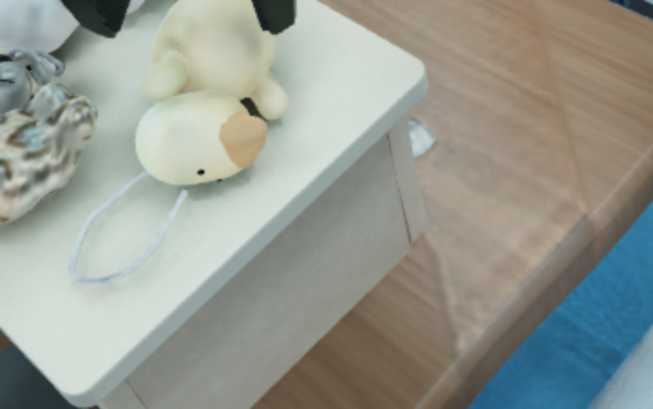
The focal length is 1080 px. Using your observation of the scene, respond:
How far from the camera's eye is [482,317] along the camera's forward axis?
0.398 meters

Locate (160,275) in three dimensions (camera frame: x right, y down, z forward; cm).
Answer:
(-4.8, 2.1, 31.0)

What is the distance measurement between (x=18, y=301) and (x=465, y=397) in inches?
6.58

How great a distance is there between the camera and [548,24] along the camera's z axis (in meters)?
0.469

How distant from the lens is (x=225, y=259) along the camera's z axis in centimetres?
31.0

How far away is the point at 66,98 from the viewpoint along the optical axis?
315mm

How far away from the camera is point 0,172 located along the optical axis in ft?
1.020

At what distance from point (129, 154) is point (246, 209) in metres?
0.047

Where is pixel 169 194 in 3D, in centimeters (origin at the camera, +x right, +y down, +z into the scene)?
(-4.8, -0.3, 32.6)

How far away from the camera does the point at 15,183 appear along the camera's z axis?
314 millimetres

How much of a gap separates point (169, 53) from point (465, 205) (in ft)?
0.508

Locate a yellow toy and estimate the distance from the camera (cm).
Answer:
(203, 138), 30.7 cm

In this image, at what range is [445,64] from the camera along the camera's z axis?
0.467 meters

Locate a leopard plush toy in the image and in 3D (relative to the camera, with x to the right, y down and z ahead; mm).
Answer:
(33, 123), at (-88, -24, 318)

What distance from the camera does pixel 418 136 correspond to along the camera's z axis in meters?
0.446
